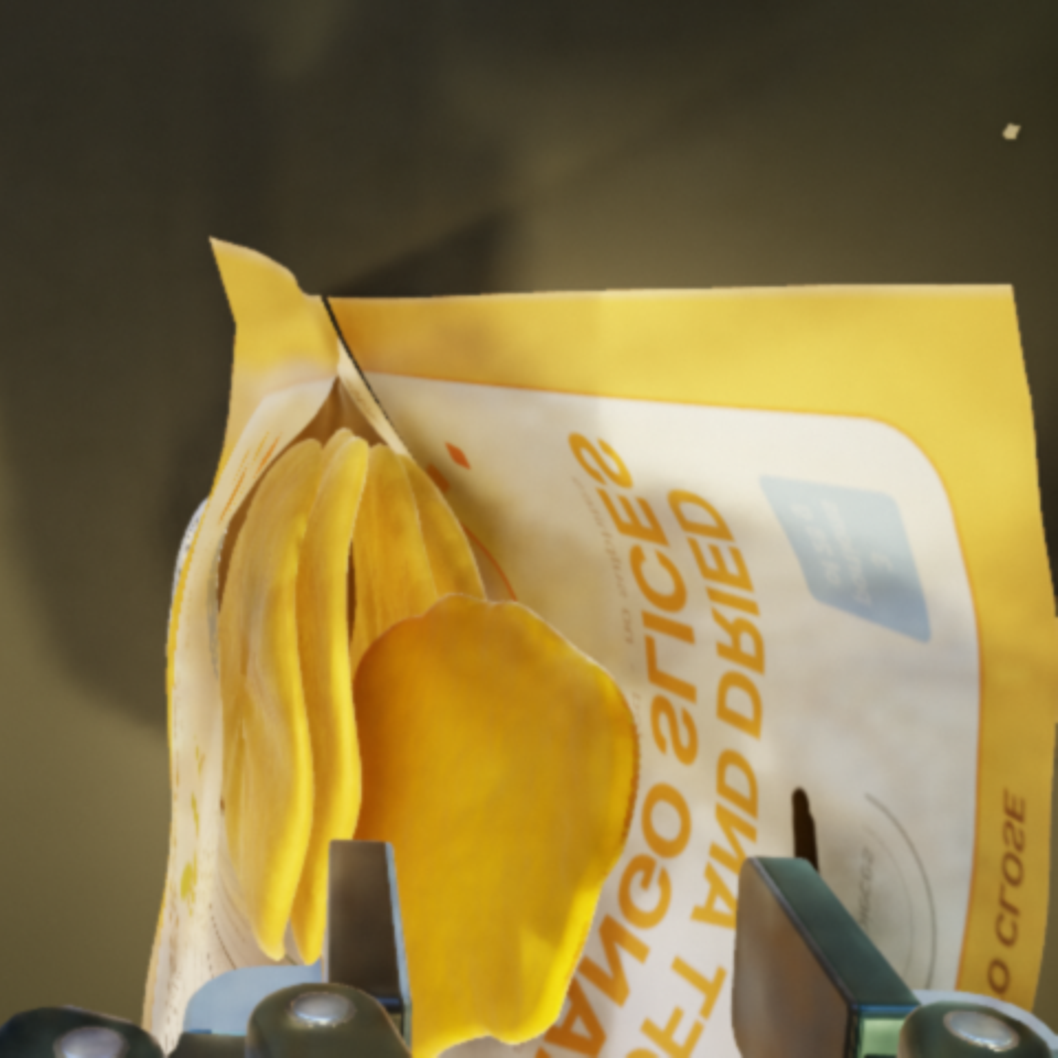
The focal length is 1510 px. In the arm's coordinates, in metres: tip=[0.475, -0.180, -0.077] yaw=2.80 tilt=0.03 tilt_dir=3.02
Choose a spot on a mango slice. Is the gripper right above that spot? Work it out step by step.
Mango slice: pixel (263, 765)
Spot straight below the gripper: (551, 899)
Gap right in the image ≈ -0.034 m
Gap up in the image ≈ -0.005 m (measured parallel to the ground, though from here the point appears above the landing spot)
Image right, in the arm's axes = (cos(yaw), sin(yaw)) = (cos(2.80), sin(2.80)) = (-0.942, 0.335)
Image up, in the arm's axes = (-sin(yaw), cos(yaw)) = (-0.335, -0.942)
Move = gap right * image right + gap up * image up = -0.034 * (-0.942, 0.335) + (-0.005) * (-0.335, -0.942) = (0.034, -0.007) m
Goal = tip + move = (0.475, -0.180) + (0.034, -0.007) = (0.509, -0.187) m
Length of the move = sqrt(0.034^2 + (-0.007)^2) = 0.035 m
Lined up (within 0.02 m)? 0.035 >= 0.02, so no
